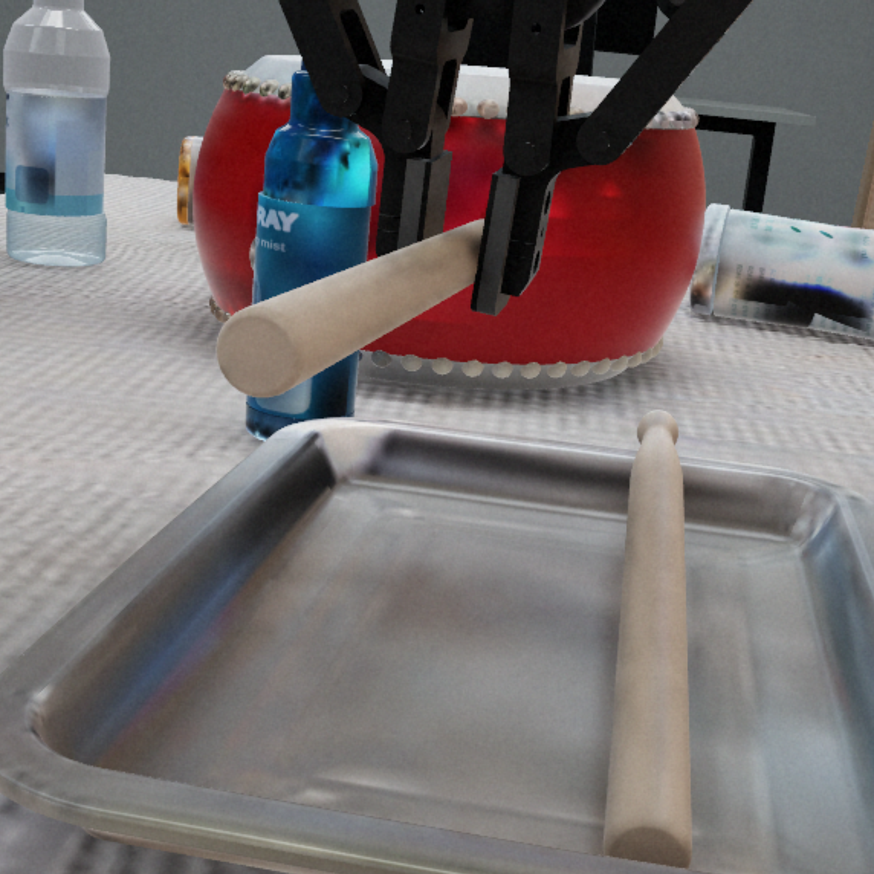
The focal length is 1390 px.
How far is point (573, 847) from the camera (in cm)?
25.8
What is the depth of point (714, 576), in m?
0.402
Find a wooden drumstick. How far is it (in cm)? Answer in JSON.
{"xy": [258, 364], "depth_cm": 23.1}
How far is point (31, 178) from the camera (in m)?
0.752
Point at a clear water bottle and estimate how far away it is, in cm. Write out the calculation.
Location: (42, 49)
Opposite edges: (6, 132), (105, 132)
Size in pixels = 105 - 6 = 99 px
True size: about 5.2 cm
Depth = focal length * true size / size in pixels = 1390 * 5.2 / 99 = 73.0 cm
